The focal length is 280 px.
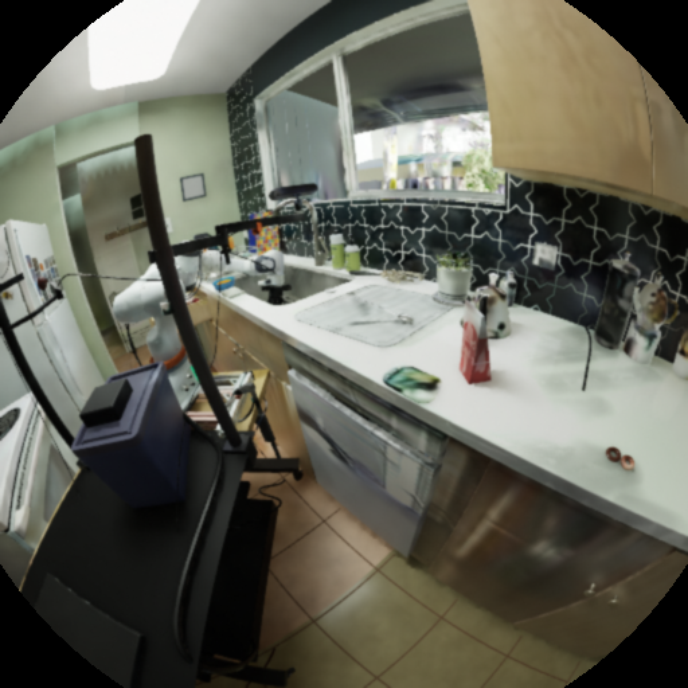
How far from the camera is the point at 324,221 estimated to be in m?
1.427

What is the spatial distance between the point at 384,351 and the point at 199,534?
59.6 cm

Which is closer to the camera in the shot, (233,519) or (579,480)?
(579,480)

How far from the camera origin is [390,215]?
110.6cm

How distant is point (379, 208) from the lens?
3.711ft

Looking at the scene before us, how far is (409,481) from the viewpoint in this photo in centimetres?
62.1

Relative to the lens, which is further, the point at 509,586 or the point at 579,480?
the point at 509,586

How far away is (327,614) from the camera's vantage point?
739mm

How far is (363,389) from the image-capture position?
0.626m

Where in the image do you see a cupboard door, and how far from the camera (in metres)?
(570, 543), 0.317 metres

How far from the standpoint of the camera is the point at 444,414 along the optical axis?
47.0cm

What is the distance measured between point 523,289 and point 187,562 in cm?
119.0

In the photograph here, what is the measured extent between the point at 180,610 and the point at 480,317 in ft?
2.561

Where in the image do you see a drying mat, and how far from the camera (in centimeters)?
[423,311], 84.6 centimeters

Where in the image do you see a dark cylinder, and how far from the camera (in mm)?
(616,316), 515 mm

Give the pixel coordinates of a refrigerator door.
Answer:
[59, 351]

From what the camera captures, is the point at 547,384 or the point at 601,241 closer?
the point at 547,384

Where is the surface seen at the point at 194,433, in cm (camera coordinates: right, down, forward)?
(-44.7, 26.7, 72.9)

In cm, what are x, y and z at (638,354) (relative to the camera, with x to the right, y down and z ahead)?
(82.7, 2.8, 47.5)

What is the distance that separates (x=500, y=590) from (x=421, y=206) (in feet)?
4.523

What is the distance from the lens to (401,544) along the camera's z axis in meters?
0.842
